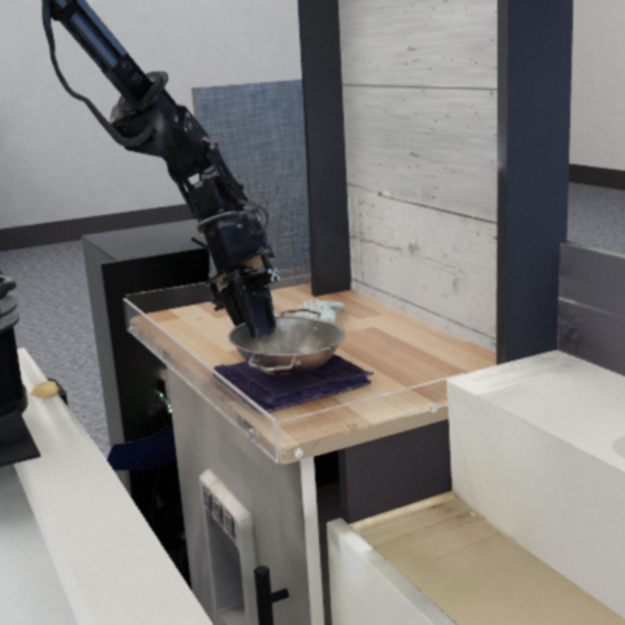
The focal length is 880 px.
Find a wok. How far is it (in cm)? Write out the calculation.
Pixel: (292, 344)
Edge pixels: (242, 357), (342, 327)
Span in pixels = sqrt((342 - 242)^2 + (357 - 327)^2) = 104 px
Physical span ≈ 9.4 cm
Distance from the camera = focal length * physical span / span in pixels = 880 * 9.4 / 104 = 79.5 cm
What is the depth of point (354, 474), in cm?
67.4
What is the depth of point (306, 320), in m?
0.786
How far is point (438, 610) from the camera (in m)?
0.575
